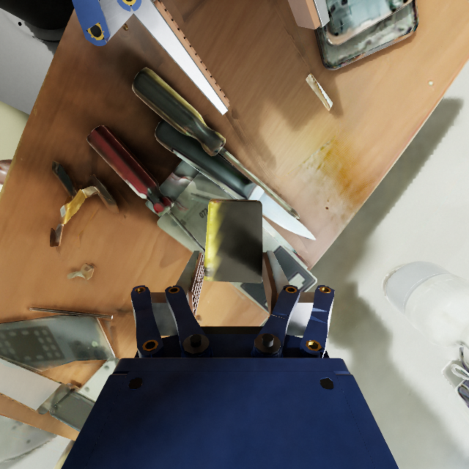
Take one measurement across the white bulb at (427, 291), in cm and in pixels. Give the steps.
Actual size ~ 8.8 cm
Edge pixels: (427, 261), (427, 339)
Apparent size = 339 - 261 = 78 px
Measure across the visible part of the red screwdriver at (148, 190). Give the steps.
Actual size ~ 1.9 cm
Edge pixels: (142, 197), (158, 182)
Apparent size = sqrt((158 - 142)**2 + (197 - 182)**2) = 22 px
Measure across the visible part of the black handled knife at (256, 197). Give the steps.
Actual size ~ 16.7 cm
Edge pixels: (156, 126), (317, 240)
Apparent size = sqrt((317 - 156)**2 + (240 - 126)**2) = 197 px
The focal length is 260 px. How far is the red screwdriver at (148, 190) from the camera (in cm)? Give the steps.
Depth = focal length * actual size / apparent size = 260 * 1.9 / 22 = 22.5 cm
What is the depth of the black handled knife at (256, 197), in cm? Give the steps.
Depth = focal length * actual size / apparent size = 260 * 16.7 / 197 = 22.0 cm
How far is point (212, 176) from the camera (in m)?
0.215
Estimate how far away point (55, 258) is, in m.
0.257
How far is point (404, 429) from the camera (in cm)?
32.1
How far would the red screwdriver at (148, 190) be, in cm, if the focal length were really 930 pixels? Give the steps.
Depth = focal length * actual size / apparent size = 930 * 1.9 / 22 = 80.3 cm
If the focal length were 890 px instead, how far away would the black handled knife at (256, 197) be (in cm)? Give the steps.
Depth = focal length * actual size / apparent size = 890 * 16.7 / 197 = 75.4 cm
